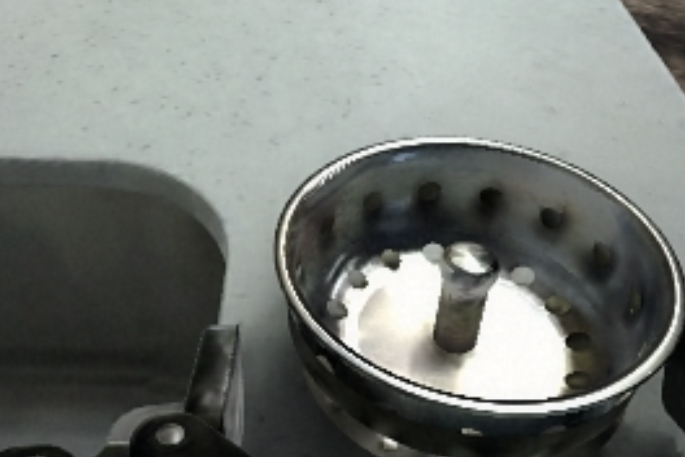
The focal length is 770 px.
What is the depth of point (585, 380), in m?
0.169
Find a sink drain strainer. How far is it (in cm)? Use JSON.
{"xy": [400, 312], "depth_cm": 18.1}
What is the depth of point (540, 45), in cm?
29.6
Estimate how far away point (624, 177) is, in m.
0.231
